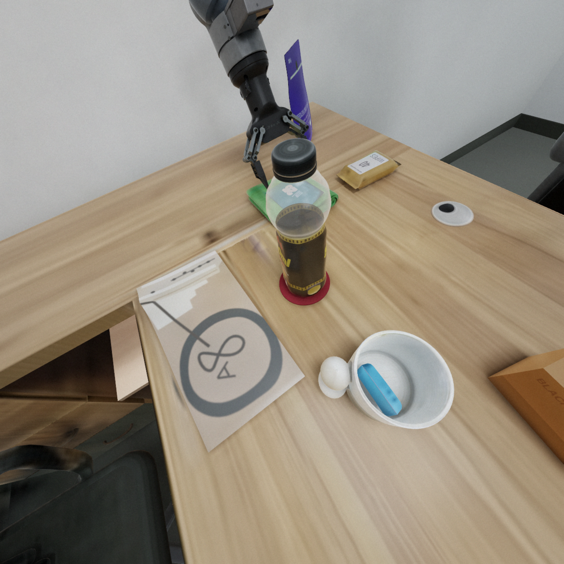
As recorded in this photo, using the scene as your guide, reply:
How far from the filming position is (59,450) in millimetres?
520

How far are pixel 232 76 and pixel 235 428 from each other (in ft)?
1.76

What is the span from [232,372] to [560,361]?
0.37m

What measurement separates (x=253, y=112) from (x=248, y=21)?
0.10 metres

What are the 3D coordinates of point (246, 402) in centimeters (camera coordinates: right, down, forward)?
(-4.9, 17.0, 29.3)

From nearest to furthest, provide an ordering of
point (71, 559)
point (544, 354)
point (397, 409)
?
point (397, 409) < point (544, 354) < point (71, 559)

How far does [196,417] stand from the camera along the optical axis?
0.29 meters

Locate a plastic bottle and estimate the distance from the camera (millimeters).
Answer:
(284, 199), 200 millimeters

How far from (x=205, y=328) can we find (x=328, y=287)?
0.23 meters

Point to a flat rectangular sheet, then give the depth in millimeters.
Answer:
(207, 325), 362 millimeters

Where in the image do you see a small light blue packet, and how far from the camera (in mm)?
(371, 376), 212 mm

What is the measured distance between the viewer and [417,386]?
25.9 cm

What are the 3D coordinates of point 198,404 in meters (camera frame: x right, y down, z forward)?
(-0.121, 0.176, 0.300)

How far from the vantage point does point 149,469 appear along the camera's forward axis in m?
0.56

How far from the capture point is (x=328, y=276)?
37.7 centimetres

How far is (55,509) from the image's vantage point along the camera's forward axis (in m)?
0.53

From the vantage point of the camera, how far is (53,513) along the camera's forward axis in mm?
529

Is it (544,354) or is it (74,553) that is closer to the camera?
(544,354)

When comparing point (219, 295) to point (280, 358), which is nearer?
point (280, 358)

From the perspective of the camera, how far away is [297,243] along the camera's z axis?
24.4cm
